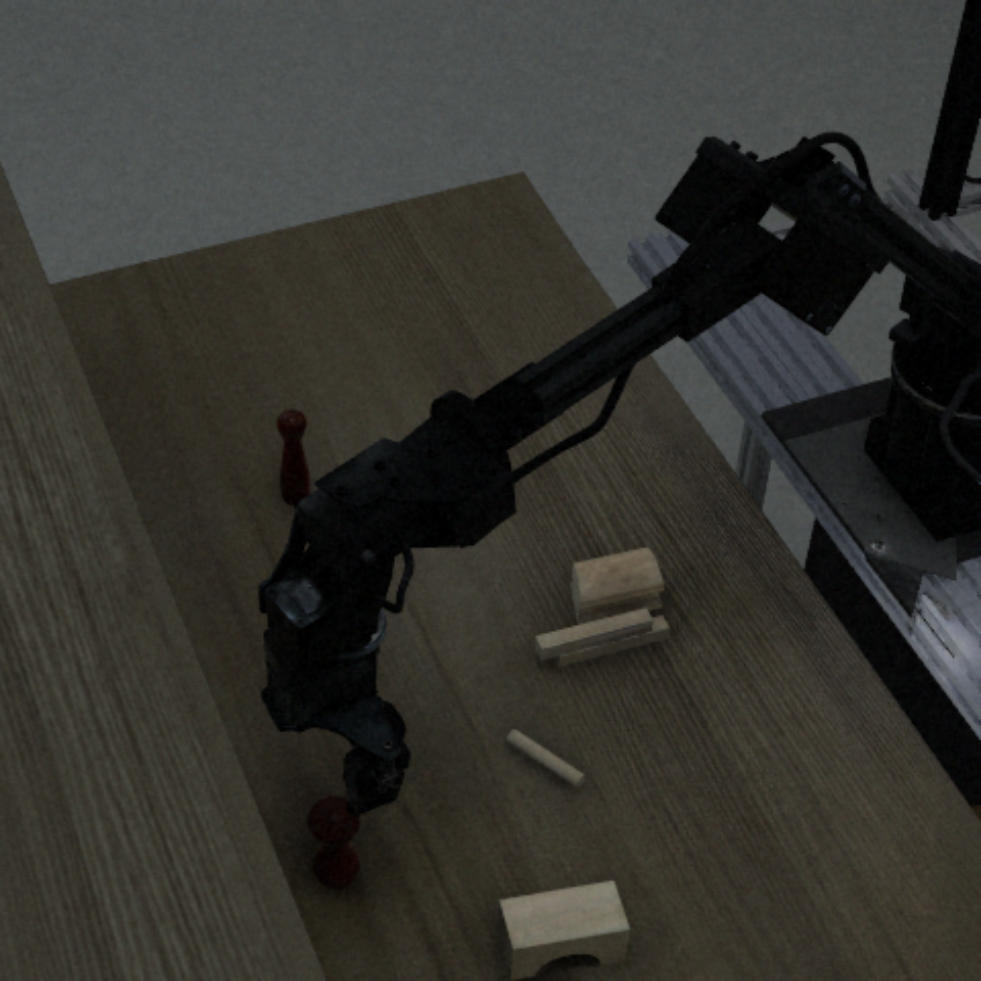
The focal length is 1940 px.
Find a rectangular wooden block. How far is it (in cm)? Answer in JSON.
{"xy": [544, 930], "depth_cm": 96.5}
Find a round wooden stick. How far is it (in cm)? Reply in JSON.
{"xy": [520, 744], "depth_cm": 107.6}
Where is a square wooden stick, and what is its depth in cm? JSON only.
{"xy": [601, 632], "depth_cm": 111.4}
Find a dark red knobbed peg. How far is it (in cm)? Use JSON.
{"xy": [342, 857], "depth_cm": 100.6}
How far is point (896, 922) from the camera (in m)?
0.997
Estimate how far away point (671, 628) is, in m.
1.141
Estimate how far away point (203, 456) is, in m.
1.254
